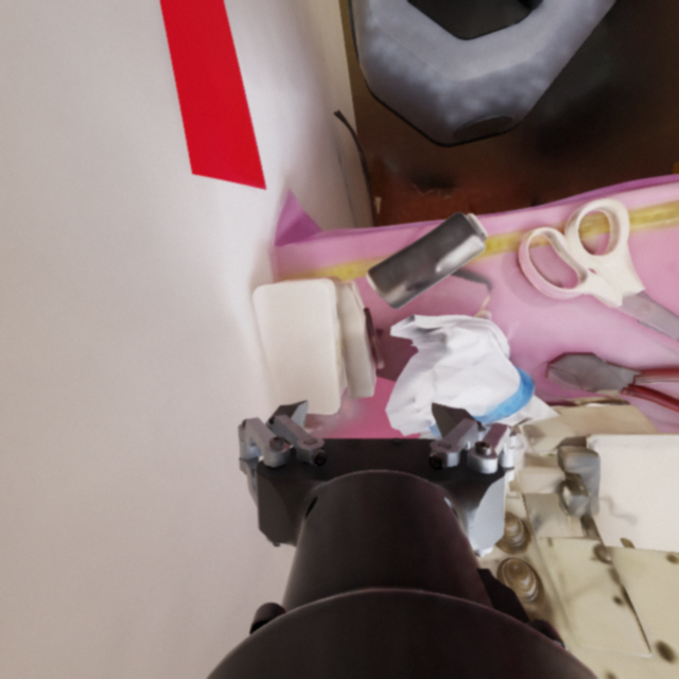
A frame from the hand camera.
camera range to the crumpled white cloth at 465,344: 27 centimetres
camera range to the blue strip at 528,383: 28 centimetres
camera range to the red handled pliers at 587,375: 30 centimetres
